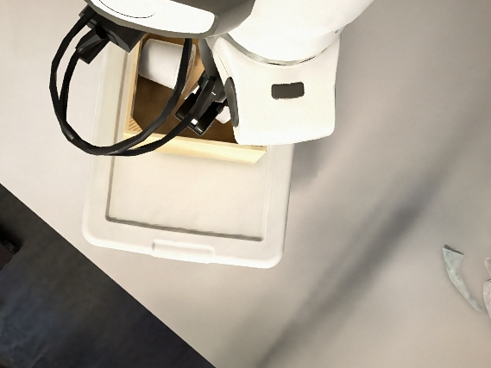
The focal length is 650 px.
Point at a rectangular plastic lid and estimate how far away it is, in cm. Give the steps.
Pixel: (205, 211)
Edge pixels: (85, 189), (288, 206)
Size in the image = sqrt((288 - 85)**2 + (206 - 189)**2) = 204 px
Physical size ~ 19.9 cm
Depth = focal length * physical size / size in the image = 650 * 19.9 / 204 = 63.4 cm
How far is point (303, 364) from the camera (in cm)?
74.3
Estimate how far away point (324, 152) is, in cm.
78.5
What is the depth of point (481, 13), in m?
0.829
